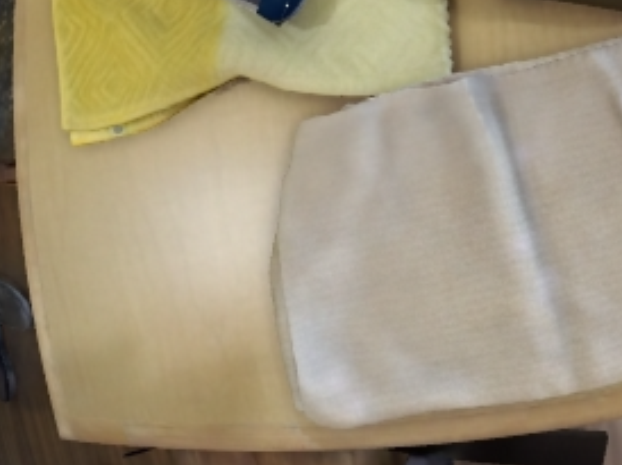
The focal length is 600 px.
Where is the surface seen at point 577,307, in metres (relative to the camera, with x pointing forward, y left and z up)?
(0.351, -0.166, -0.051)

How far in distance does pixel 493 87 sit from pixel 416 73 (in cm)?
5.1

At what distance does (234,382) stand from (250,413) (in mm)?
26

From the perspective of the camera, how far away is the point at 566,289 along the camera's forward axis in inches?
13.94

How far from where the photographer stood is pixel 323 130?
389mm

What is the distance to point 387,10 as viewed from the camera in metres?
0.38

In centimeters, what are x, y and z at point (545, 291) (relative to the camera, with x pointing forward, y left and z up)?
(35.2, -14.4, -4.0)

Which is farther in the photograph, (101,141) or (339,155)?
(101,141)

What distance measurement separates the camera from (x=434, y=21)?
1.196ft

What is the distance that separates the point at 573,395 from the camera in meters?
0.36

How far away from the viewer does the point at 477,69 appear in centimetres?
36.0

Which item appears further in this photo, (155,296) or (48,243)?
(48,243)

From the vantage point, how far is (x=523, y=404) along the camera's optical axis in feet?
1.23

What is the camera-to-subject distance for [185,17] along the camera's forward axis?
0.42 metres

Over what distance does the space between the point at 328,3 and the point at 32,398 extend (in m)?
1.52

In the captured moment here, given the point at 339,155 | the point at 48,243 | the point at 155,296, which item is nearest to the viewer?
the point at 339,155

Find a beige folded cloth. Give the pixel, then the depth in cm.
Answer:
[387,305], 38.7 cm

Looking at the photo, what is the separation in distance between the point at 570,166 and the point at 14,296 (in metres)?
1.51
